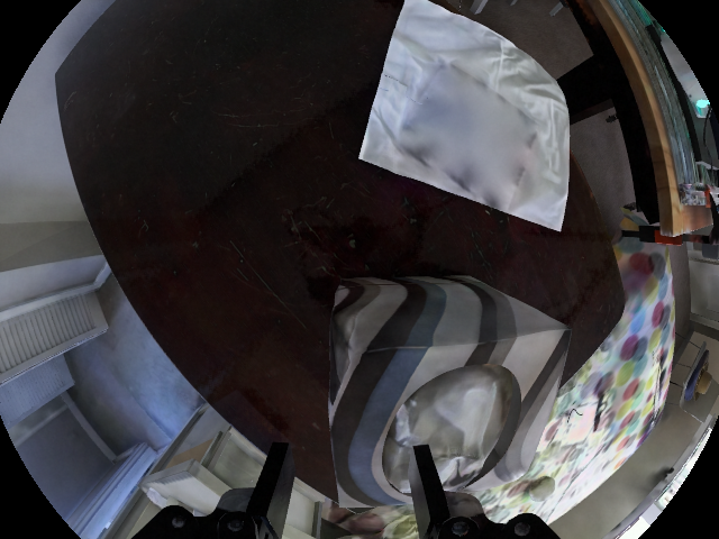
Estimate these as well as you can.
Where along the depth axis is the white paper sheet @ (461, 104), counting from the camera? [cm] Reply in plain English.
In camera coordinates, the white paper sheet @ (461, 104) has a depth of 19.8 cm.
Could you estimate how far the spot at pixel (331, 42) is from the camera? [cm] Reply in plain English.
Looking through the camera, the spot at pixel (331, 42) is about 18.6 cm away.
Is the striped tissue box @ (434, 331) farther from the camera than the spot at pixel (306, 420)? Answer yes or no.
no
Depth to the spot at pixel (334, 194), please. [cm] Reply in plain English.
The distance from the camera to the spot at pixel (334, 194) is 20.8 cm.
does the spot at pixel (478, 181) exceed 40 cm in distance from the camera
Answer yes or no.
no
